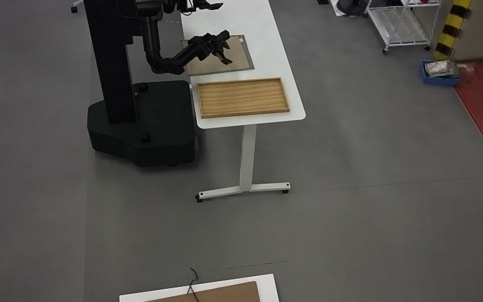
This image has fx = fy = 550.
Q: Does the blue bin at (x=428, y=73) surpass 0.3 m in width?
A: Nope
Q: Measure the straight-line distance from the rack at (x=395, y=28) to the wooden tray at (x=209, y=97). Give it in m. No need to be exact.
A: Estimated: 2.1 m.
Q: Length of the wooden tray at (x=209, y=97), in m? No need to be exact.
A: About 0.5 m.
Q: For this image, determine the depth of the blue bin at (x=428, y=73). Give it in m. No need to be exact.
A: About 4.5 m.
